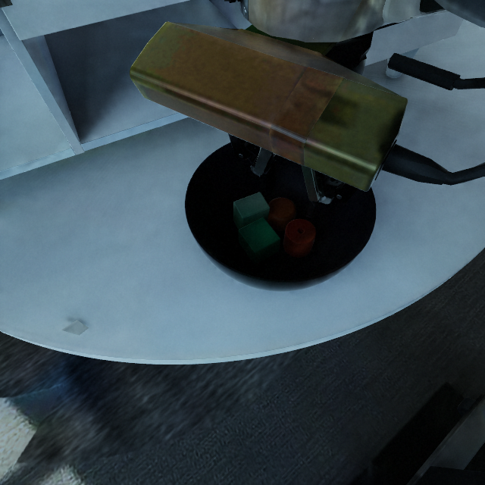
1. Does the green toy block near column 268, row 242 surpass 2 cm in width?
yes
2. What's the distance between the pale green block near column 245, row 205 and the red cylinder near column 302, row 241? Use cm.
6.6 cm
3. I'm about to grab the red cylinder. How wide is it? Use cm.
2.8 cm
